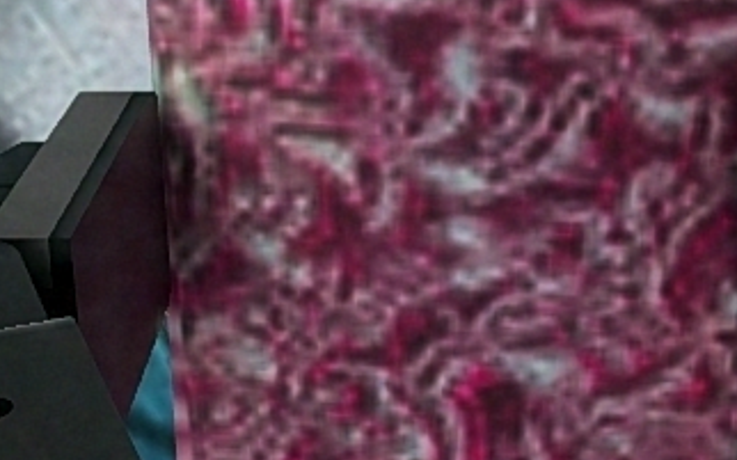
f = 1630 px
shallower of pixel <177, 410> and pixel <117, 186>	pixel <117, 186>
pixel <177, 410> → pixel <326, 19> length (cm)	4.4
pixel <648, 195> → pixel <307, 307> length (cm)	3.5
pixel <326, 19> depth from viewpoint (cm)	14.7
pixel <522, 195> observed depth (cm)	15.3
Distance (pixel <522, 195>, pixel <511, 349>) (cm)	1.6
